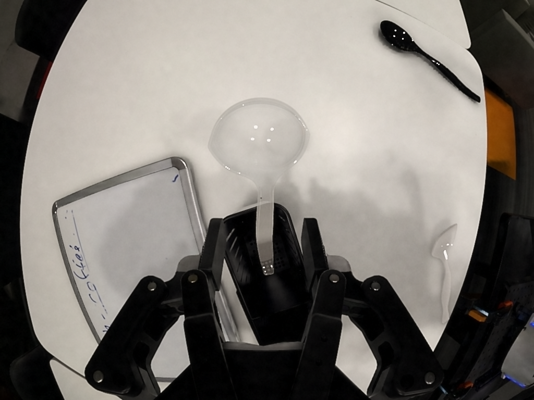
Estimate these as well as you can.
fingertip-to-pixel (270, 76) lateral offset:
Right by 0.3 inches
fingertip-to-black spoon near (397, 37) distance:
15.8 inches
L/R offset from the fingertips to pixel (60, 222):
Left by 13.8 inches
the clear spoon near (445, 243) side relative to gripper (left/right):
Right
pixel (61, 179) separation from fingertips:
15.5 inches
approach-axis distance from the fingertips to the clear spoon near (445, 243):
3.7 inches
